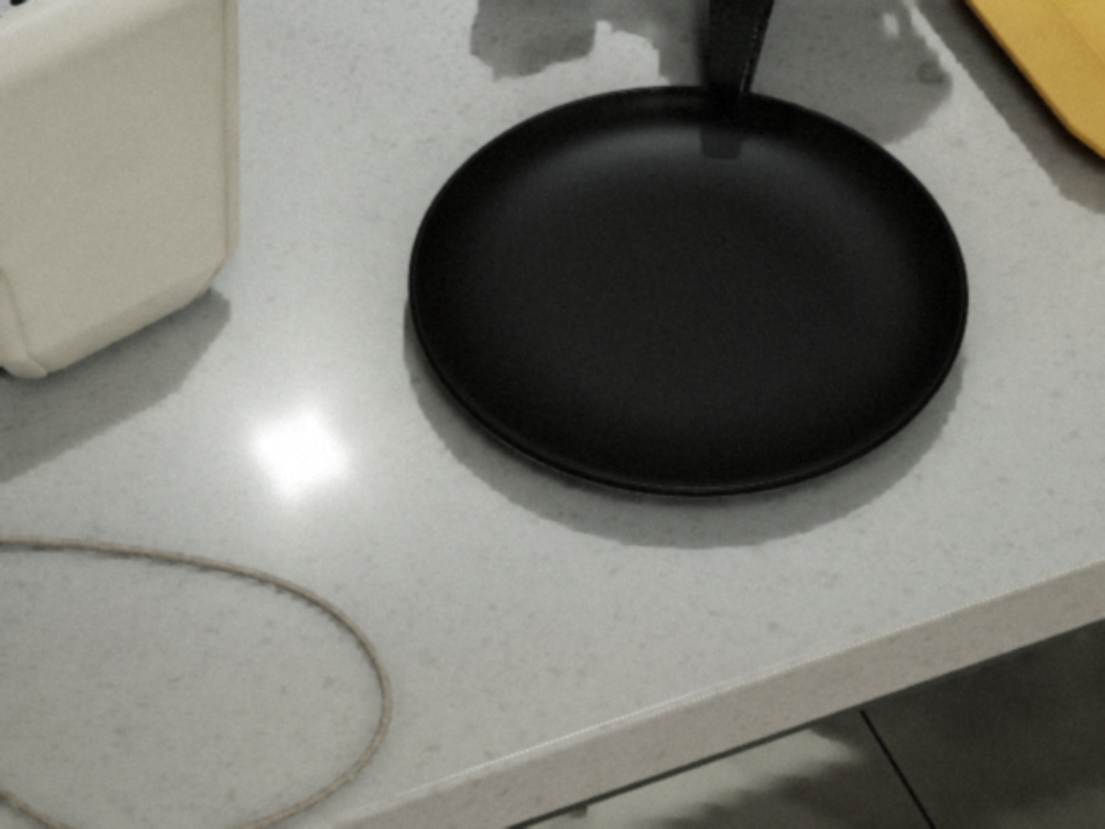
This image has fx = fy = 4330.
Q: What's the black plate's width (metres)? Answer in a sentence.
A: Edge to edge, the black plate spans about 0.20 m.
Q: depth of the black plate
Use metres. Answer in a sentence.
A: The z-distance from the camera to the black plate is 1.57 m.
